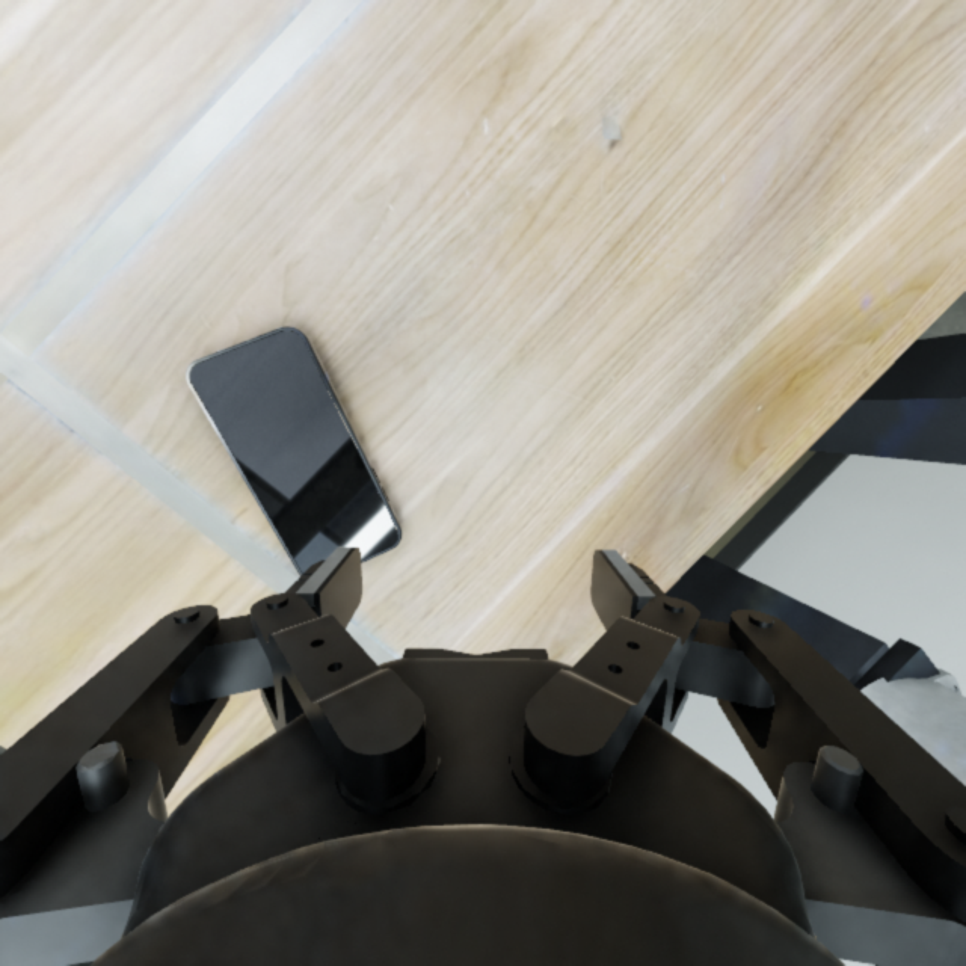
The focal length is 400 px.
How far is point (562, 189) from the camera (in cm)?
28.1
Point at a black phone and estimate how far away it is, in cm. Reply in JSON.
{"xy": [292, 485], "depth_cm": 27.1}
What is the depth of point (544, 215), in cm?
28.2
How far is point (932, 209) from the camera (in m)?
0.33
